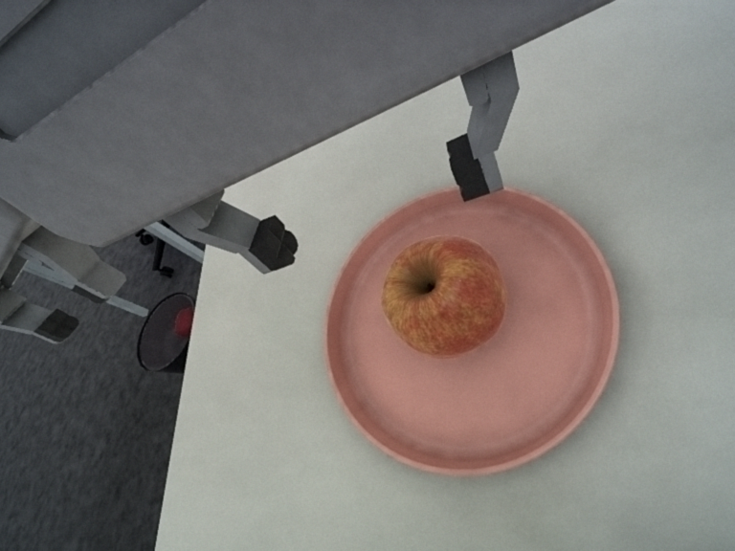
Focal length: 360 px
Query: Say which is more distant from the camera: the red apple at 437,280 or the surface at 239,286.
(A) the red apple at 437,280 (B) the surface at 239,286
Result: B
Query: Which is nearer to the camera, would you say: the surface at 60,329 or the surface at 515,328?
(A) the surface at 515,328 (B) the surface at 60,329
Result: A
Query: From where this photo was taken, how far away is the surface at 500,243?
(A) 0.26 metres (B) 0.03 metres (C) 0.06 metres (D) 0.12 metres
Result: A
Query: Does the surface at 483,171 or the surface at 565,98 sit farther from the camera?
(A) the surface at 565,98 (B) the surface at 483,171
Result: A
